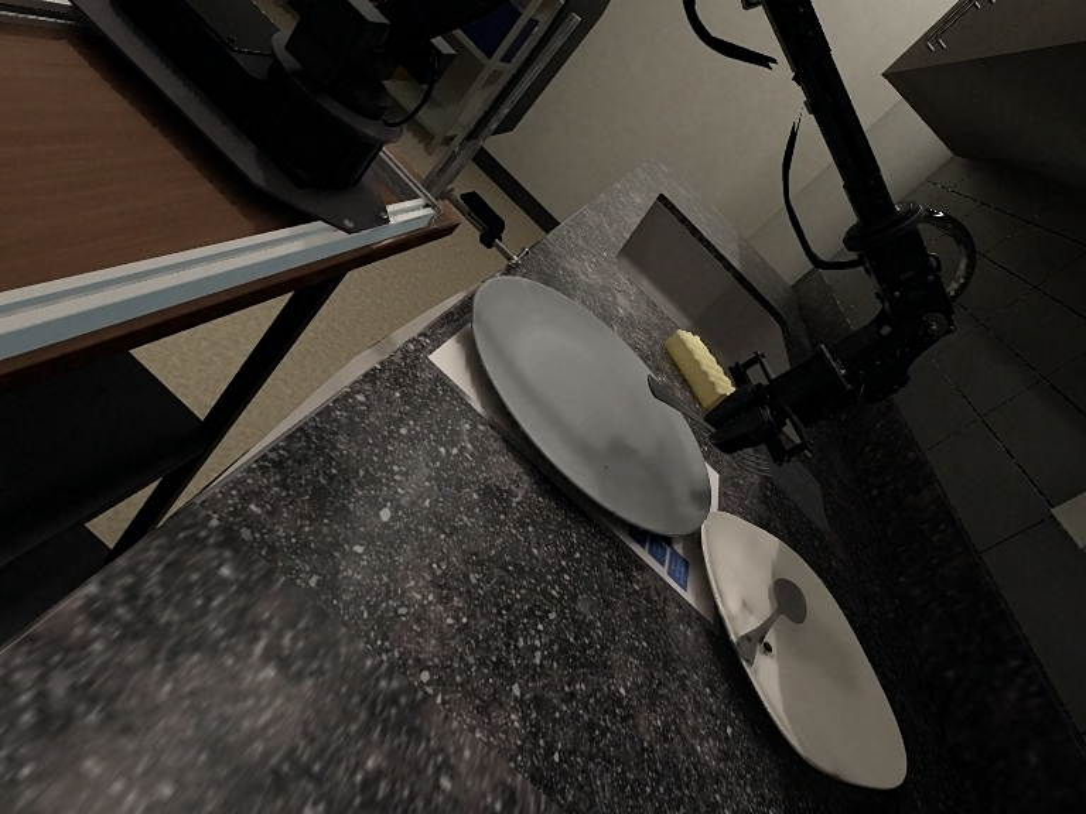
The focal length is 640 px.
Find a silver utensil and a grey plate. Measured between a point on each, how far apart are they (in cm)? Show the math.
Silver utensil: pixel (788, 598), depth ≈ 55.9 cm
Grey plate: pixel (610, 400), depth ≈ 57.2 cm
Offset in the image plane ≈ 23.1 cm
Depth offset = 57.2 − 55.9 = 1.3 cm
Total distance = √(offset in the image plane² + depth offset²) = √(23.1² + 1.3²) = 23.1 cm
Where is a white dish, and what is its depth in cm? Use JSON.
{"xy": [805, 701], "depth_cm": 47.3}
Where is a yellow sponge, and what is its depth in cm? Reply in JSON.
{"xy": [692, 368], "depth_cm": 76.4}
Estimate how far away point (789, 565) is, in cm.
59.0
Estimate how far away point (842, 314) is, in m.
1.600
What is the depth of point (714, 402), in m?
0.741
